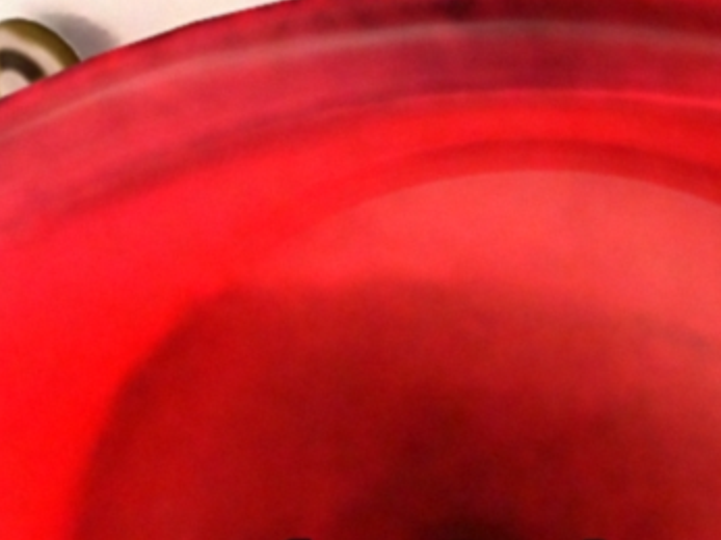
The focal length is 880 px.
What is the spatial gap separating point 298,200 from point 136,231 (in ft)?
0.08

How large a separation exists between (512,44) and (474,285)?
0.193 feet

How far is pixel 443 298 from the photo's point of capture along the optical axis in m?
0.11

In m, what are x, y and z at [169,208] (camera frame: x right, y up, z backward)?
(-0.016, 0.006, -0.082)

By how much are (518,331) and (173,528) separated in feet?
0.17

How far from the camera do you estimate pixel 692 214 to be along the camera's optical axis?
9.9 centimetres

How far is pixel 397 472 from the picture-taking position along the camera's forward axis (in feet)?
0.38

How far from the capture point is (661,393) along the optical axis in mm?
107

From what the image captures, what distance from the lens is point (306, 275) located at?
0.11 meters

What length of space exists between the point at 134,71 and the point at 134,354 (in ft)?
0.22

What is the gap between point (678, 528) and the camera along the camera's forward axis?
11.3cm

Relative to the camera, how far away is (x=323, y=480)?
0.12 metres

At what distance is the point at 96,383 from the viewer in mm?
115

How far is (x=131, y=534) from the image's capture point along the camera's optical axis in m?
0.13

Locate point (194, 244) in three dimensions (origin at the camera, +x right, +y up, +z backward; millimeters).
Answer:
(-17, 3, -101)

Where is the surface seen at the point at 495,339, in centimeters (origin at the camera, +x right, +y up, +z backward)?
(1.7, -0.8, -10.9)

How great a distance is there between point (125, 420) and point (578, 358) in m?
0.06
